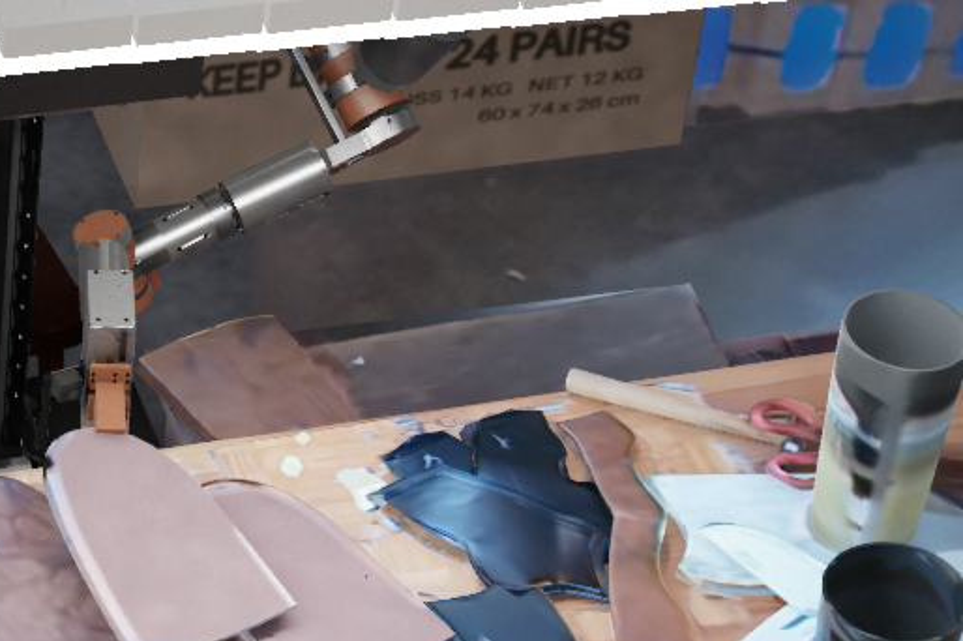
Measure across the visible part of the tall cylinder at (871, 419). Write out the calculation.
Physical size ≈ 11.3 cm
Edges: (826, 412), (945, 432)
Size in pixels = √((945 − 826)² + (432 − 412)²) = 121 px
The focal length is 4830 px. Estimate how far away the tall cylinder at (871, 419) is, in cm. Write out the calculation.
Distance from the camera = focal length × physical size / size in pixels = 4830 × 11.3 / 121 = 451.1 cm
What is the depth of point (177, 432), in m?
5.109
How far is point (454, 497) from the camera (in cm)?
455.8
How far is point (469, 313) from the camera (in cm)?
529.5
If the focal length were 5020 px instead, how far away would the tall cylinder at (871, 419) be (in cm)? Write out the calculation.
Distance from the camera = focal length × physical size / size in pixels = 5020 × 11.3 / 121 = 468.8 cm
